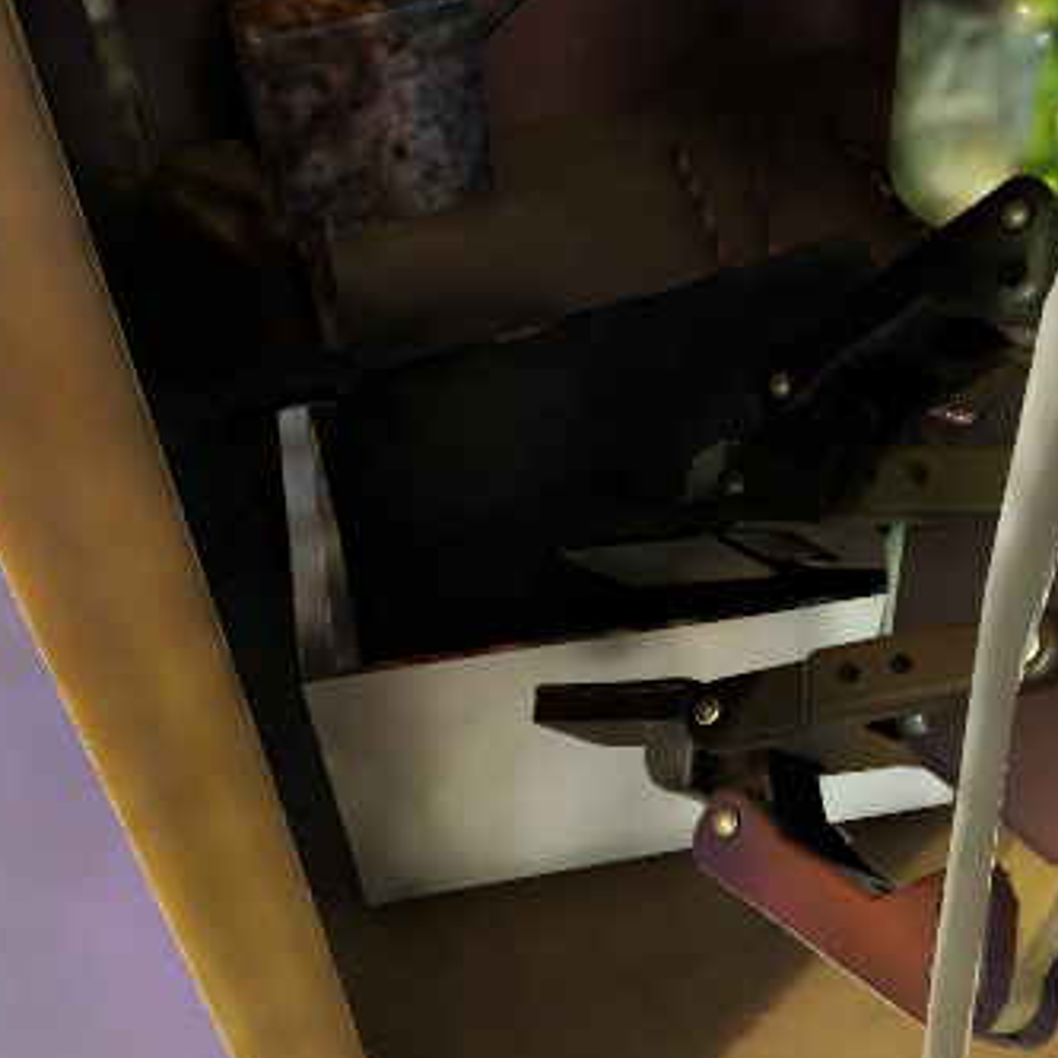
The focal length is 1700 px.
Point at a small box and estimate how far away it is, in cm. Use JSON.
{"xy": [401, 65], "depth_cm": 50.6}
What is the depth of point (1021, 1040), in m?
0.25
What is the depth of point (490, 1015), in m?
0.37
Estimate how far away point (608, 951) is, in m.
0.38
